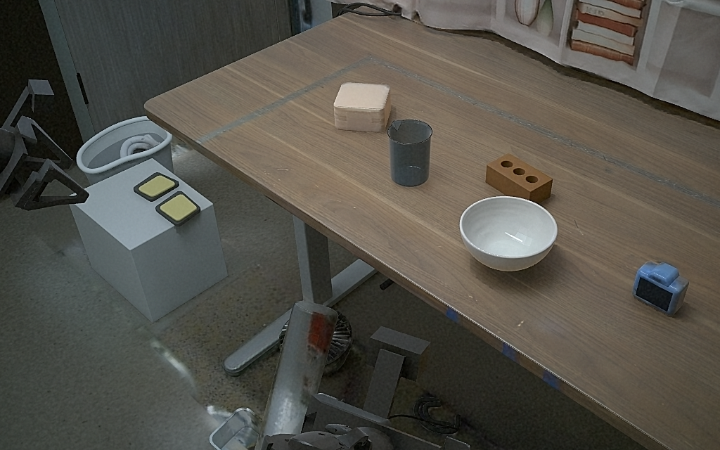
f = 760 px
Please tell me the depth of the beige block at 351,107 as seen from the camera.

4.7 ft

Distance between the beige block at 351,107 and the measuring cup at 415,152 please

0.7 ft

Determine whether point 349,446 or the brown block at 512,183 is closer to the camera.

point 349,446

If you measured from the camera, how much farther would point 171,190 be than the white bowl at 511,231?

3.6 ft

